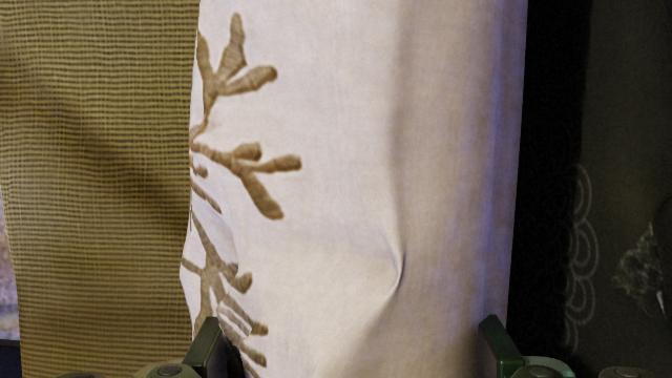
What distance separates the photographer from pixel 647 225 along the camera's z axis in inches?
9.23

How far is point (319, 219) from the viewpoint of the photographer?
15.7cm

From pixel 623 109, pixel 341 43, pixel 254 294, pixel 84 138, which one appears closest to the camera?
pixel 341 43

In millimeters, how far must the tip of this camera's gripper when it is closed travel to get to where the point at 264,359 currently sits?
48

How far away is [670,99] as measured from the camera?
22.3cm

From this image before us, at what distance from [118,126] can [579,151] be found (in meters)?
0.45

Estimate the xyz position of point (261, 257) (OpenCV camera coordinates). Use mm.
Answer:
(-18, 17, 163)

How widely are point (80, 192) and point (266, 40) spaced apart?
1.673 ft

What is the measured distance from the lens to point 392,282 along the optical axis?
0.516ft

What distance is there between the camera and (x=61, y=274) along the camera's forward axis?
0.62 metres

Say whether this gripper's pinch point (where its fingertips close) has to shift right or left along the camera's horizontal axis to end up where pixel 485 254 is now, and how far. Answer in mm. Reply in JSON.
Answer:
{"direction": "right", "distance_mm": 37}

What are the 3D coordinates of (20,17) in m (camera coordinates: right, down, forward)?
(-0.293, -0.159, 0.607)

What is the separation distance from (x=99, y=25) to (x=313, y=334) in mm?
517

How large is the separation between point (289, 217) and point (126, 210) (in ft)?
1.58

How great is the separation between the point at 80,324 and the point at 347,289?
21.22 inches

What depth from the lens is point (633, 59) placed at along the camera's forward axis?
0.23 metres

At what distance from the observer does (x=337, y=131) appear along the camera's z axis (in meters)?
0.15

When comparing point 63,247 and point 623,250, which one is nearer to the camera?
point 623,250

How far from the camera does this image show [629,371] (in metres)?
0.15

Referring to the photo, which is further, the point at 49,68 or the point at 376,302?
the point at 49,68

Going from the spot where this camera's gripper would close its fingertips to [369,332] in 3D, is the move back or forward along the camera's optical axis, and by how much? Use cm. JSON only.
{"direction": "back", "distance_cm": 5.2}

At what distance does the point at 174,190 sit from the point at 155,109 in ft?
0.24

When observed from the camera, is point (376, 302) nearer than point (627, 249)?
Yes

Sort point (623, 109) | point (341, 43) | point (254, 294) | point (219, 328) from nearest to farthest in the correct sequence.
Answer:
point (341, 43) < point (254, 294) < point (219, 328) < point (623, 109)

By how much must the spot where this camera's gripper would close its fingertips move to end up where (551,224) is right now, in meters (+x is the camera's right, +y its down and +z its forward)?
(0.089, -0.032, 0.076)

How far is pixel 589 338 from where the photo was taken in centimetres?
26.8

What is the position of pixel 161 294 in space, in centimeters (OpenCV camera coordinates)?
(-16.3, 9.9, 61.1)
